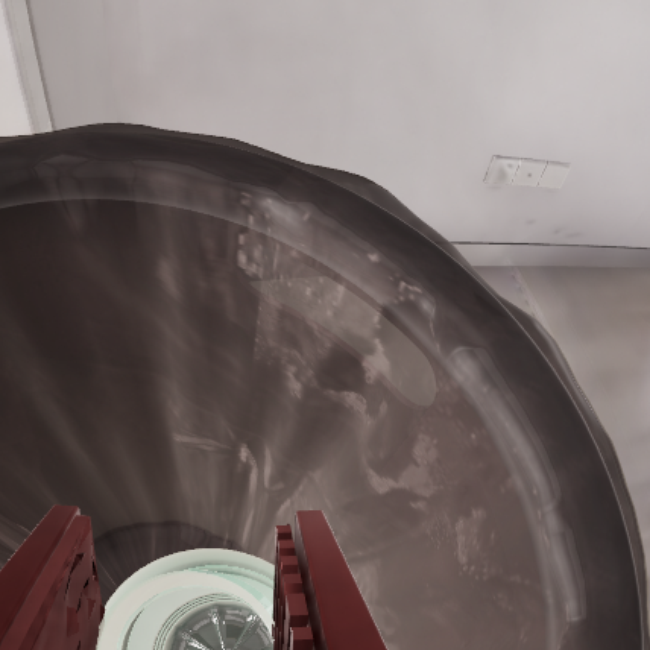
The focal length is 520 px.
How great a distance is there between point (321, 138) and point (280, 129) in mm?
100

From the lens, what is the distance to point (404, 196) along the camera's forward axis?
1338mm

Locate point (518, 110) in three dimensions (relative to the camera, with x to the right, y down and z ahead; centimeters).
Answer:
(49.3, -51.7, 115.8)

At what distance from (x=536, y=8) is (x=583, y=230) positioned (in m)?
0.801

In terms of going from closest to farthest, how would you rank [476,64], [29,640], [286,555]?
[29,640], [286,555], [476,64]

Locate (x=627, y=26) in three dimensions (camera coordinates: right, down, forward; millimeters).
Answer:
(766, -698, 981)

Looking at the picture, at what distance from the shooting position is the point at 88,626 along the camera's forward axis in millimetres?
58

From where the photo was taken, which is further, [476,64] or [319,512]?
[476,64]

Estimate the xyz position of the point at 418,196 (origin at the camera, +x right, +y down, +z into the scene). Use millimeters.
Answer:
(253, -336, 1345)

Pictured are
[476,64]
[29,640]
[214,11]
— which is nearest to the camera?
[29,640]

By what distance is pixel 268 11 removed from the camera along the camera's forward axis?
0.885 meters

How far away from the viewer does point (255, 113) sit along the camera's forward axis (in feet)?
3.511

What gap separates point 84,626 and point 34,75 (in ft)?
1.491

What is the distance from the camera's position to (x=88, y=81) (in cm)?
62.7

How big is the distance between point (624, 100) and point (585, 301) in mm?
661

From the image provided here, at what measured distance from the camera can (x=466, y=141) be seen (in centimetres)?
122.0

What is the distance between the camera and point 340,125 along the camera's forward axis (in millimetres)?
1133

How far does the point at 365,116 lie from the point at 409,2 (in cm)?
28.9

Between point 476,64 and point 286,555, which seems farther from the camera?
point 476,64

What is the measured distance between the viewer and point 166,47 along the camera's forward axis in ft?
2.964

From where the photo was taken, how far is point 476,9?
936 mm

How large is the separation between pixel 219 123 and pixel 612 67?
3.247ft

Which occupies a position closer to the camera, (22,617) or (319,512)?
(22,617)
